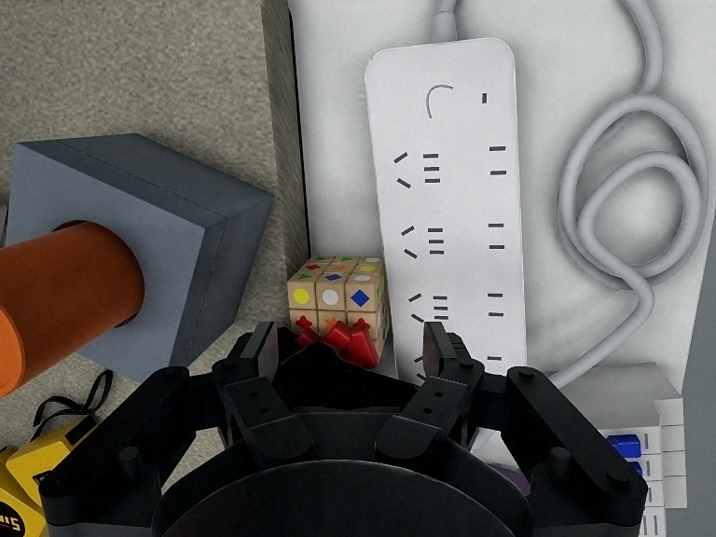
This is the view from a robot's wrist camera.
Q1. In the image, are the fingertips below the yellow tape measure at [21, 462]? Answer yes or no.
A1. No

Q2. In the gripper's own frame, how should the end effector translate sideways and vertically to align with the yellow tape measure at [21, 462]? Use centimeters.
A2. 24.1 centimeters to the left, 14.2 centimeters down

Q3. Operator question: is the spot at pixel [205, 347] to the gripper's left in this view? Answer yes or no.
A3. Yes

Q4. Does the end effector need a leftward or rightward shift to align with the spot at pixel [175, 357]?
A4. Left

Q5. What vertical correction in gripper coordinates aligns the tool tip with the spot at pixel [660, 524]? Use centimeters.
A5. 12.7 centimeters down

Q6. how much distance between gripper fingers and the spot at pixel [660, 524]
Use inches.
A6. Approximately 8.6 inches

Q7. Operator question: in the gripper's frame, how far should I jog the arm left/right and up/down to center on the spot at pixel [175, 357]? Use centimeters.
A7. 8.5 centimeters to the left, 1.7 centimeters down

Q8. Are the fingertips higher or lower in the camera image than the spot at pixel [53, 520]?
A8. Higher

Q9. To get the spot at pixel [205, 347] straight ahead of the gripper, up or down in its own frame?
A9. Down

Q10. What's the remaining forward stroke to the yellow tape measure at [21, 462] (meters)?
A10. Approximately 0.099 meters

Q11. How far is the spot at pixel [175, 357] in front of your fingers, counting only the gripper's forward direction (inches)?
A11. Approximately 0.7 inches

